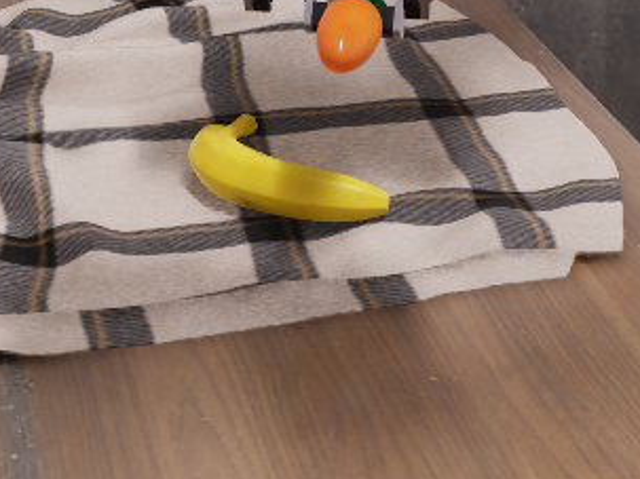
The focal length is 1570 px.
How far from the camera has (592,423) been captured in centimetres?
84.3

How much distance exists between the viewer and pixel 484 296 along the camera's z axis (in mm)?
964

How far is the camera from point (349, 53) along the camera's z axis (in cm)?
93.9

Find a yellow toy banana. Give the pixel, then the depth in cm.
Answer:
(222, 174), 104.4 cm

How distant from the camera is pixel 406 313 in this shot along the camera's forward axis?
0.95 metres

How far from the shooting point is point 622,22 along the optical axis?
6.376ft

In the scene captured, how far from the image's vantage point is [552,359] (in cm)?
89.9

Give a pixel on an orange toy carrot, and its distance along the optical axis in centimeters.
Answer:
(336,41), 93.9 centimeters

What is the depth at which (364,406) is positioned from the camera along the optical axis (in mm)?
862
